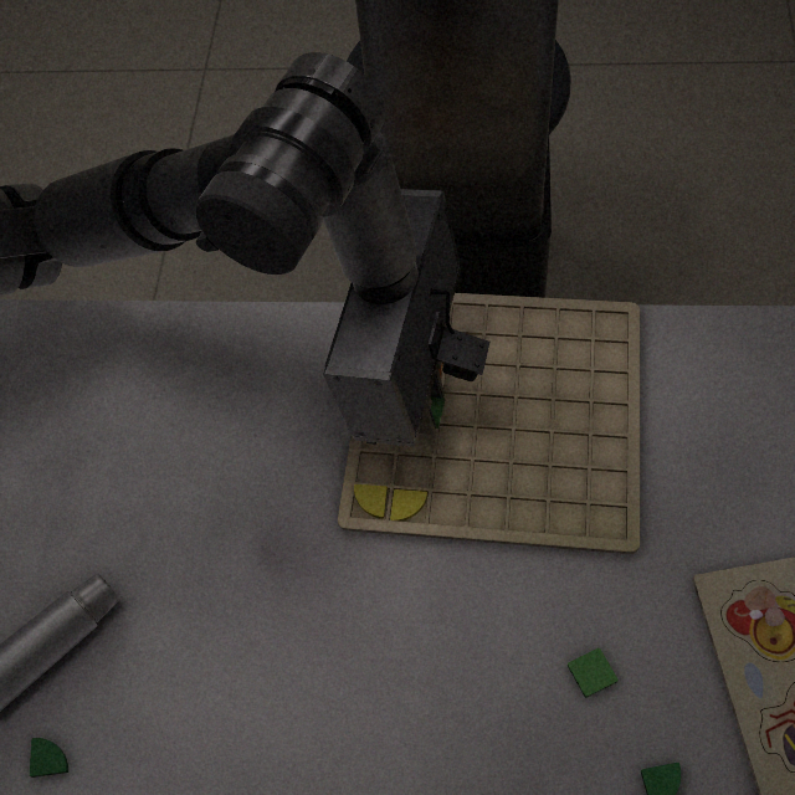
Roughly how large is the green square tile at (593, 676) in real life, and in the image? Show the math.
Actual size ≈ 2.6 cm
Edges: (583, 655), (601, 690)
Apparent size = √((601 - 583)² + (690 - 655)²) = 39 px
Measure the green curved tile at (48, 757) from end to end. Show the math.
Actual size ≈ 2.6 cm
Edges: (29, 757), (66, 757)
Apparent size = 66 - 29 = 37 px
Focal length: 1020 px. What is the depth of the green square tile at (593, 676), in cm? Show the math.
Depth = focal length × actual size / apparent size = 1020 × 2.6 / 39 = 68.0 cm
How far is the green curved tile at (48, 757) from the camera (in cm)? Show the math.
Depth = focal length × actual size / apparent size = 1020 × 2.6 / 37 = 71.7 cm
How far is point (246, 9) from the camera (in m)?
2.209
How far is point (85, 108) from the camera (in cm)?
208.7
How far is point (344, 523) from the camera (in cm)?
76.4
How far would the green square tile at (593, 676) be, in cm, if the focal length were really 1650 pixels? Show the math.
Depth = focal length × actual size / apparent size = 1650 × 2.6 / 39 = 110.0 cm
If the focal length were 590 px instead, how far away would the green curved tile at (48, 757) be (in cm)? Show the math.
Depth = focal length × actual size / apparent size = 590 × 2.6 / 37 = 41.5 cm
